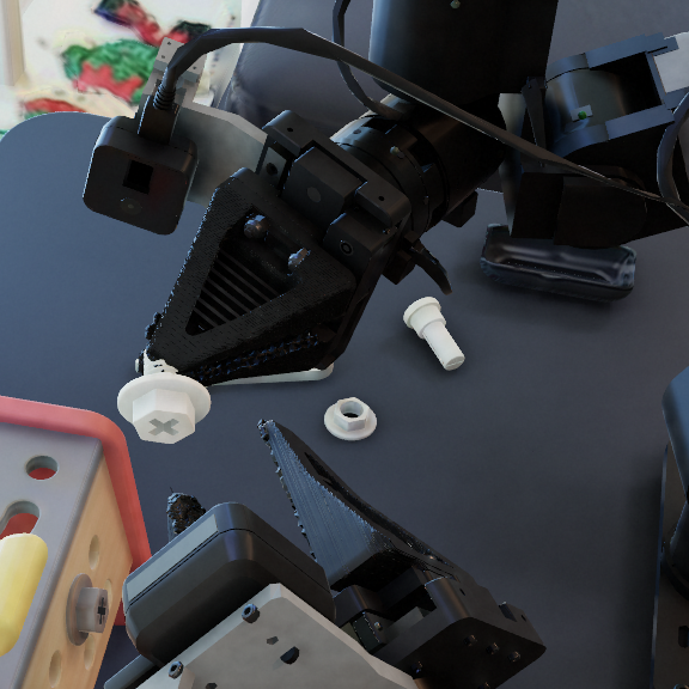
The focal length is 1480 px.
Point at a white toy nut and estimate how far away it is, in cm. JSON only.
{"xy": [339, 424], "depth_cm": 95.2}
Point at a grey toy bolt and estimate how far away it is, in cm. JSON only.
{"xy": [93, 616], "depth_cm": 69.2}
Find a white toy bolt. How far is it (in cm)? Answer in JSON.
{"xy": [146, 403], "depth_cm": 52.9}
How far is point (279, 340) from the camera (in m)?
0.578
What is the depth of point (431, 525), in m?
0.899
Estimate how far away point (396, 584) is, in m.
0.412
